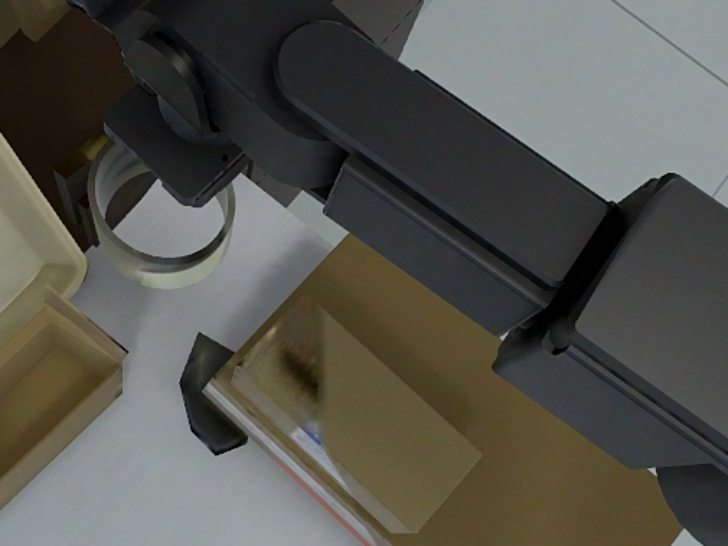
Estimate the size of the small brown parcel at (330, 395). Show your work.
Actual span: about 16.0 cm
Edges: (264, 335), (443, 499)
Span in the image = sqrt((443 - 264)^2 + (499 - 335)^2) = 243 px
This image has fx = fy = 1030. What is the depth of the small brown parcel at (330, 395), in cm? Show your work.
Depth = focal length * actual span / span in the image = 1030 * 16.0 / 243 = 67.8 cm
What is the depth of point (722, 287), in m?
0.384
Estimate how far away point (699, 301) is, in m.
0.383
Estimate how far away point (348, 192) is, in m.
0.435
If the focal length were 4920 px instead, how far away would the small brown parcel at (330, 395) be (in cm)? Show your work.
Depth = focal length * actual span / span in the image = 4920 * 16.0 / 243 = 324.0 cm
